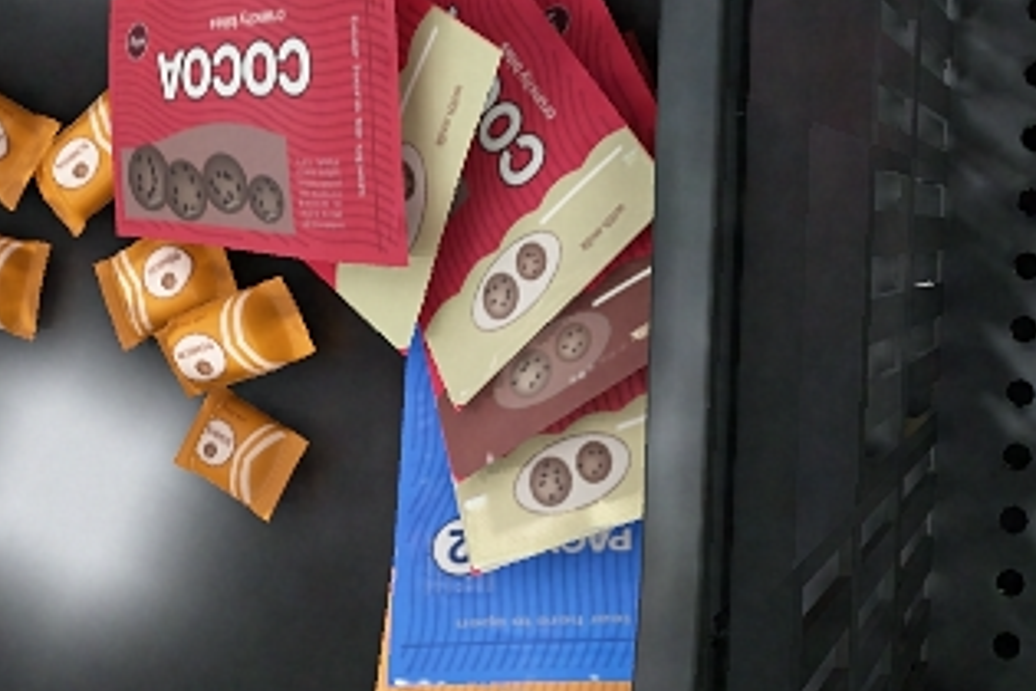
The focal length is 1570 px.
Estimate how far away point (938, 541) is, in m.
0.514
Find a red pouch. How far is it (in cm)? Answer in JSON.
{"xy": [287, 54], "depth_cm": 53.3}
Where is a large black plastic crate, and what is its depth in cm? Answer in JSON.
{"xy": [784, 689], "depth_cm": 28.6}
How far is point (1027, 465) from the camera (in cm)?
51.8
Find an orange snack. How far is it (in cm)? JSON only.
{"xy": [231, 432], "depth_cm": 58.7}
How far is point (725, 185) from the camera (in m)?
0.241
